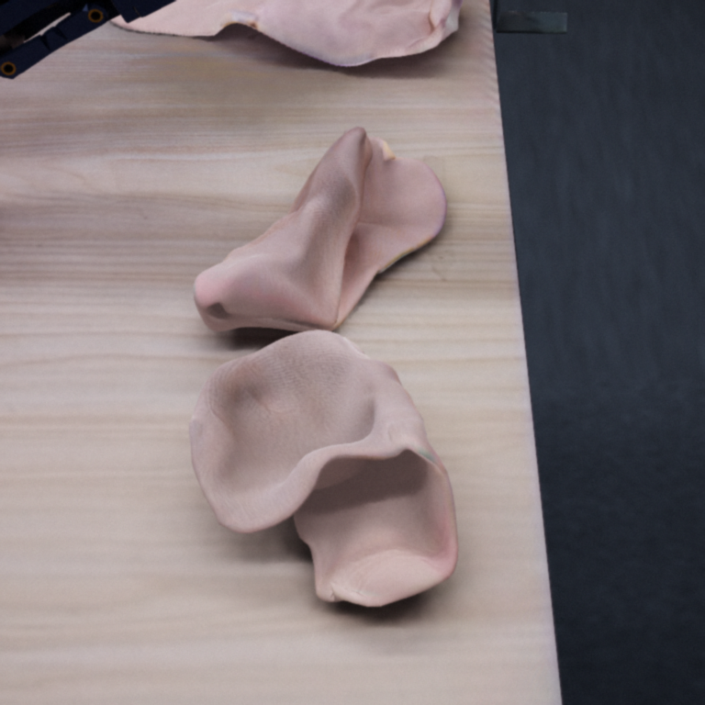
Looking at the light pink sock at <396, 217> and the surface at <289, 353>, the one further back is the light pink sock at <396, 217>.
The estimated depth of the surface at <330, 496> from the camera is 0.662 metres.
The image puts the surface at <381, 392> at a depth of 0.664 metres.
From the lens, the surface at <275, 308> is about 0.733 metres away.
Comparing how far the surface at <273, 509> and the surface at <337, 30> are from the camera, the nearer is the surface at <273, 509>.
